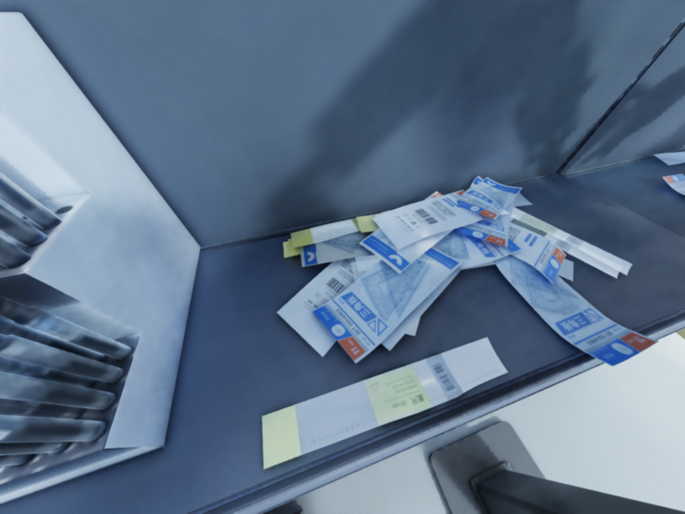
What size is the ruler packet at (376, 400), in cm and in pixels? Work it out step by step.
True size ≈ 24.8 cm
Edge pixels: (262, 442), (498, 356)
Apparent size = √((498 - 262)² + (442 - 356)²) = 251 px
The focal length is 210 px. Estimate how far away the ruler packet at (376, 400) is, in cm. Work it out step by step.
Depth = focal length × true size / apparent size = 210 × 24.8 / 251 = 20.7 cm
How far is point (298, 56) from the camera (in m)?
0.21
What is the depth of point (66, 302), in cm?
14.2
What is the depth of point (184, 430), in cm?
19.2
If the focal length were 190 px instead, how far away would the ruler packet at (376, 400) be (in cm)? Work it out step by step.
Depth = focal length × true size / apparent size = 190 × 24.8 / 251 = 18.8 cm
